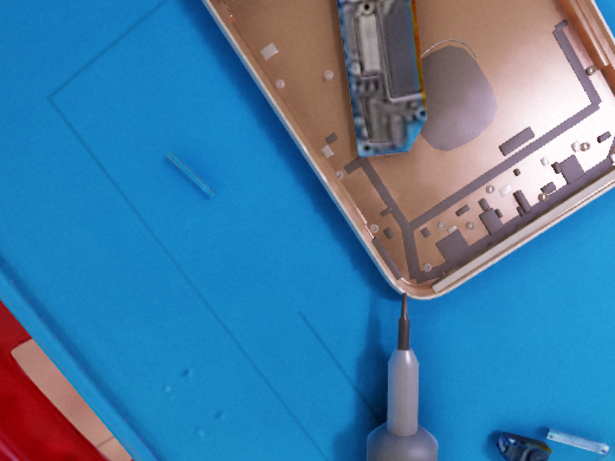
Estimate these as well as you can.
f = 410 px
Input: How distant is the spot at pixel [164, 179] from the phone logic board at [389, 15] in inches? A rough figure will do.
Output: 3in
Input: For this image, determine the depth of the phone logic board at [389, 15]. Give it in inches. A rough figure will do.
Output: 4in
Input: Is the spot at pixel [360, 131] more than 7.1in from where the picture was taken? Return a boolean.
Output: false
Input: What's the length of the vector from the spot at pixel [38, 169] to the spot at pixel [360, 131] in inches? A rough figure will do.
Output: 3in
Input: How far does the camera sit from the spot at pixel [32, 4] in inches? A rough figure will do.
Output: 4in
